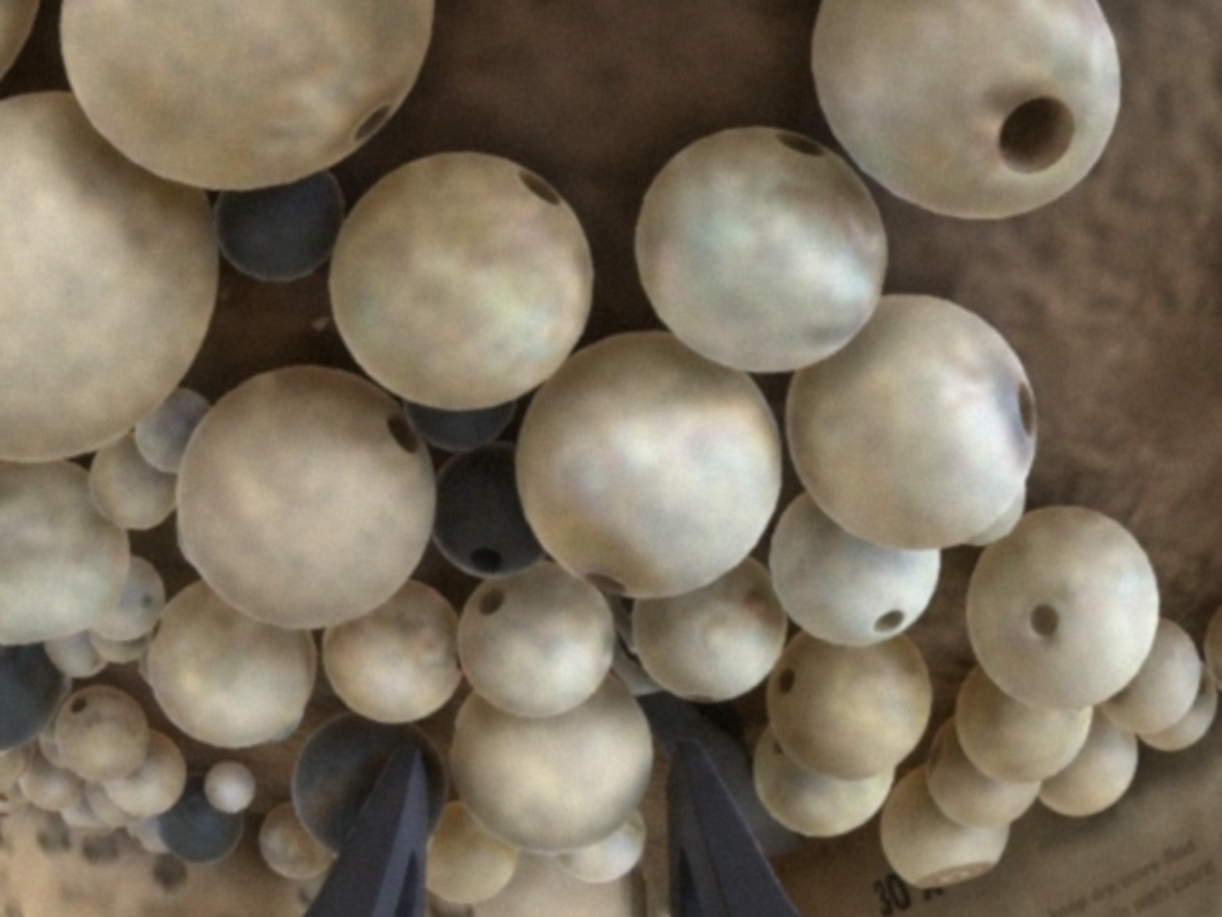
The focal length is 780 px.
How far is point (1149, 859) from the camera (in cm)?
11.3
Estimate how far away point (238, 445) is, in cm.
6.2
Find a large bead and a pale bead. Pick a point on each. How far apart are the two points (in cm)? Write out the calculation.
Large bead: at (637, 500), depth ~ 6.0 cm
Pale bead: at (341, 513), depth ~ 6.4 cm
Gap across the image ~ 2.4 cm
Depth gap = 6.4 - 6.0 = 0.4 cm
Straight-line distance = sqrt(gap across the image**2 + depth gap**2) = sqrt(2.4**2 + 0.4**2) = 2.4 cm
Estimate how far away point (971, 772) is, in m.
0.121
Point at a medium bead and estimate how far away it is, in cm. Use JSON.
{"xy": [780, 240], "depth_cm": 4.6}
